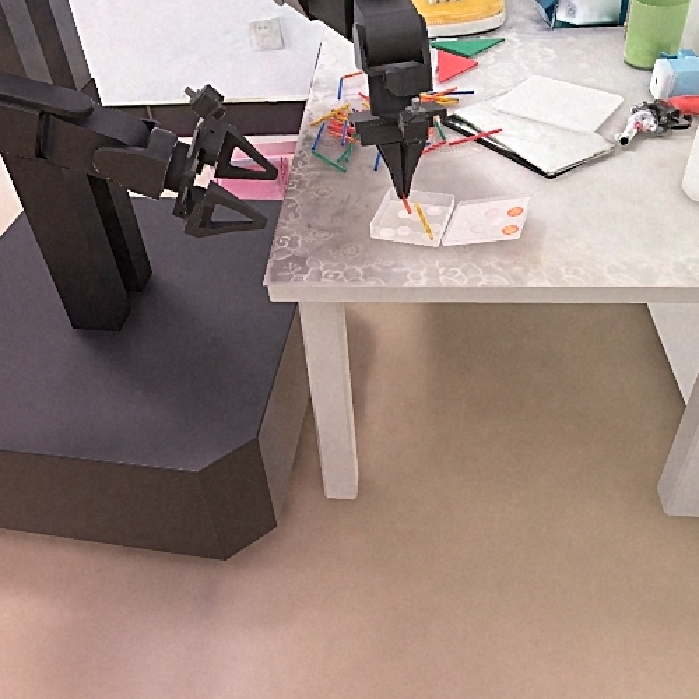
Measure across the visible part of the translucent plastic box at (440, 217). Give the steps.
True span ≈ 17.5 cm
Opposite edges: (374, 215), (524, 221)
Span in the image = √((524 − 374)² + (221 − 215)²) = 150 px
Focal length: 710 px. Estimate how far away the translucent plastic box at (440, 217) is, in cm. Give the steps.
Depth = focal length × true span / span in the image = 710 × 17.5 / 150 = 82.8 cm
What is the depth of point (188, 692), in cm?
90.7
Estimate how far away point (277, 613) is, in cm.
97.5
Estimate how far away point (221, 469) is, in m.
0.895
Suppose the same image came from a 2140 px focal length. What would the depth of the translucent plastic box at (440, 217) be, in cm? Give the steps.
Depth = focal length × true span / span in the image = 2140 × 17.5 / 150 = 249.7 cm
